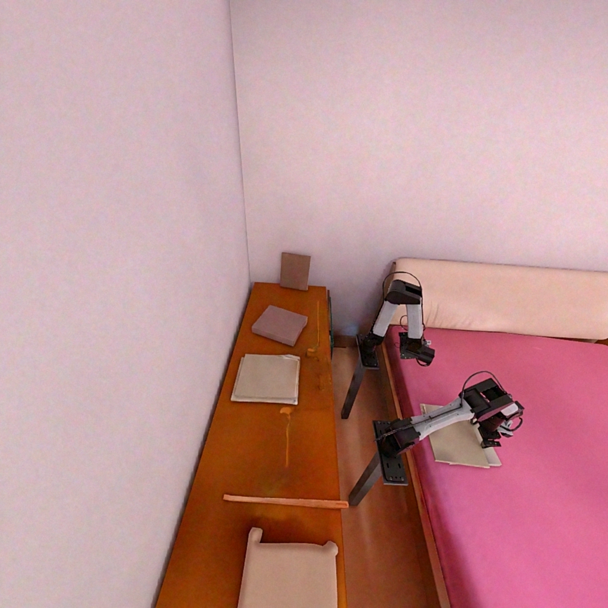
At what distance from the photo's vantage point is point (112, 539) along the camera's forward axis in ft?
1.622

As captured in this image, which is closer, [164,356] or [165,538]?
[164,356]

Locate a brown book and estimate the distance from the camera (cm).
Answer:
(297,266), 164.2 cm

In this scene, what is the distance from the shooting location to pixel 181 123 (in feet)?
2.175

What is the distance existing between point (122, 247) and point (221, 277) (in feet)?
2.075

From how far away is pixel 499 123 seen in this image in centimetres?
119.1

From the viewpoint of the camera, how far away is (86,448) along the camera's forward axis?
16.34 inches

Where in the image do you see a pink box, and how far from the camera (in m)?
(285, 323), 1.402 m

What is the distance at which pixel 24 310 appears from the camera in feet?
1.006

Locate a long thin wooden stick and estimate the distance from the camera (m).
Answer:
(294, 501), 0.837 m

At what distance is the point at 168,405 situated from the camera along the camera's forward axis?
69.1 centimetres

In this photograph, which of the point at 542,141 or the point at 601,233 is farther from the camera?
the point at 601,233

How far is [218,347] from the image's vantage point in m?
1.114

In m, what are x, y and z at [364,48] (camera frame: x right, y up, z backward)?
(0.246, 1.029, -1.041)

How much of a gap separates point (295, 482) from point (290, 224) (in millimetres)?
1251

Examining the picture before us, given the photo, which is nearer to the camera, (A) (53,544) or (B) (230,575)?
(A) (53,544)

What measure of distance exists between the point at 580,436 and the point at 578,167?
1315mm

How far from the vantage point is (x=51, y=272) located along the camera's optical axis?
33.7 centimetres

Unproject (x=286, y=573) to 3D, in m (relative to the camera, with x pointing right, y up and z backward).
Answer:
(-0.046, -0.710, -0.680)

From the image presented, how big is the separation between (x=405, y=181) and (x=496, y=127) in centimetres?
43.5
